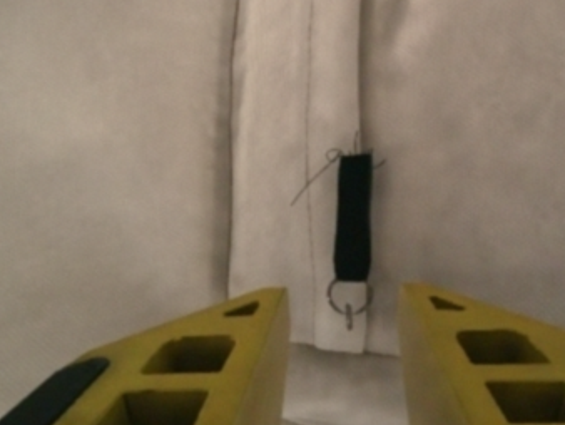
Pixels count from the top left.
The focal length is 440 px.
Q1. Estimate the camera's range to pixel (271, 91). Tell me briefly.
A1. Pixel (271, 91) appears at a camera distance of 0.125 meters.

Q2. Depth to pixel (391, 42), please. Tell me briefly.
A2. From the viewpoint of this photo, pixel (391, 42) is 0.116 meters away.

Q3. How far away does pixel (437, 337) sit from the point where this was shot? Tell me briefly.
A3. Pixel (437, 337) has a depth from the camera of 0.066 meters.

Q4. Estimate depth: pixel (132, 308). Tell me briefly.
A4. From where the picture was taken, pixel (132, 308) is about 0.147 meters away.

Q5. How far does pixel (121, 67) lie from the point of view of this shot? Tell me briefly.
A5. Measured from the camera, pixel (121, 67) is 0.141 meters away.

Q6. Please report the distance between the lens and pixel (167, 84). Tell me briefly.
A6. Pixel (167, 84) appears at a camera distance of 0.141 meters.

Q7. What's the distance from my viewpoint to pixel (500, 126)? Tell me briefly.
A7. The range from the camera to pixel (500, 126) is 0.112 meters.

